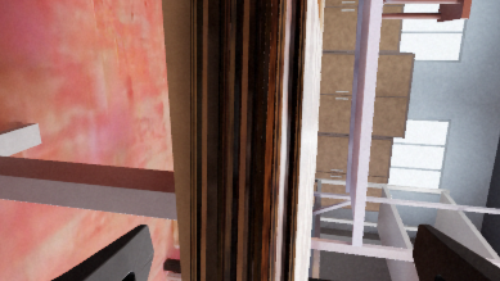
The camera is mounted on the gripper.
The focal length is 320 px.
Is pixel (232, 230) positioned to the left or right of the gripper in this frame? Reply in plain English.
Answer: With respect to the fingers, pixel (232, 230) is located on the left.
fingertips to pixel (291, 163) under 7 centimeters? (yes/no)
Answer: Yes
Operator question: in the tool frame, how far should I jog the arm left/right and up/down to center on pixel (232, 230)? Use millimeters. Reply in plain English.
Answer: Aligning the claw with pixel (232, 230) in the end effector's frame takes 22 millimeters to the left and 34 millimeters down.
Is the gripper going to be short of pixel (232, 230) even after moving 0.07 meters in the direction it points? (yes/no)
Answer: No
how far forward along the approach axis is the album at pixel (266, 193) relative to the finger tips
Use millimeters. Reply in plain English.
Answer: Depth-wise, along the approach, the album at pixel (266, 193) lies in front of the fingers by 28 millimeters.
